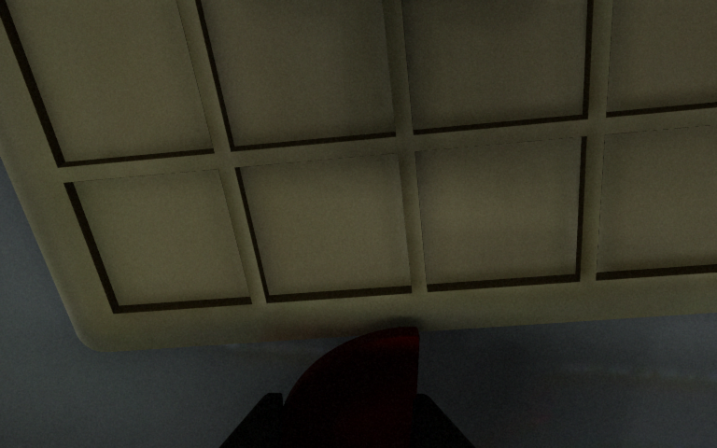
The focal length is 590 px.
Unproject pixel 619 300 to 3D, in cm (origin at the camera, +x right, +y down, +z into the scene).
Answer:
(4.6, 1.3, 10.4)

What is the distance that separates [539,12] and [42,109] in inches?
3.06

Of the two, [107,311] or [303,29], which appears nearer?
[303,29]

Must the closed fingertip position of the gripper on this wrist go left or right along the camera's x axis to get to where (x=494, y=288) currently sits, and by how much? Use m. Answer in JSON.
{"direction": "right", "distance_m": 0.026}

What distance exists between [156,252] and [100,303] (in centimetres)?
1.5

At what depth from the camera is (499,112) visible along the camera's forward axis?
0.09 metres

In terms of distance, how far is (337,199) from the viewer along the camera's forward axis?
0.10 metres

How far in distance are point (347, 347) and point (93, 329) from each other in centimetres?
4.9

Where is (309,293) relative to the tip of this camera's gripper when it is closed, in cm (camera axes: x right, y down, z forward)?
(-0.7, -2.4, -0.4)

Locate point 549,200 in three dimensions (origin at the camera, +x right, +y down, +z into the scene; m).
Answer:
(0.032, -0.004, 0.098)

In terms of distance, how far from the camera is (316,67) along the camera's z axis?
9.0 centimetres

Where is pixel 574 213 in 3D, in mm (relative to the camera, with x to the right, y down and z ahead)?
(36, -2, 99)

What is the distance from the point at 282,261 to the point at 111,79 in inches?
1.61

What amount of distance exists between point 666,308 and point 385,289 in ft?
0.16

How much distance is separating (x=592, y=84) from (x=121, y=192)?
0.08 meters

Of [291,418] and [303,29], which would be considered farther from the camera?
[291,418]

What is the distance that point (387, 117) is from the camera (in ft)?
0.30

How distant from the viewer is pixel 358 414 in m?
0.11

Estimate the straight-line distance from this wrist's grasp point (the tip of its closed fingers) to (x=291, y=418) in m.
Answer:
0.01

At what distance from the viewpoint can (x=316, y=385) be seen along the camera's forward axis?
0.10 m

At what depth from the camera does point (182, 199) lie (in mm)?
101

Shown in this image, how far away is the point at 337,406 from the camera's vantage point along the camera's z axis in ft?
0.35

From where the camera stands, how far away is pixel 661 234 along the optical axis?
10.1cm
